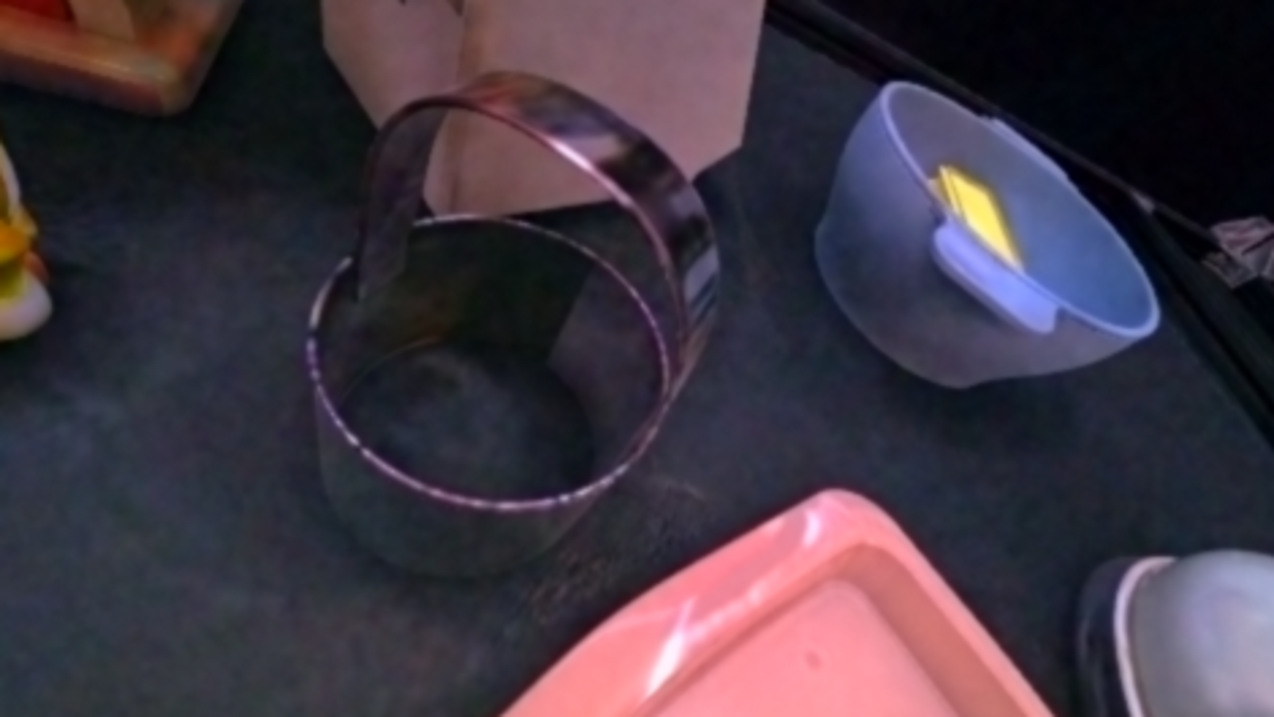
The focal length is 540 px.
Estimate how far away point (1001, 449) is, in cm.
19.6
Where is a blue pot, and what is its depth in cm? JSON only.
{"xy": [1033, 324], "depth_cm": 13.8}
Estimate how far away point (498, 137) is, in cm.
12.2
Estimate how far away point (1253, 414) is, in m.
0.33
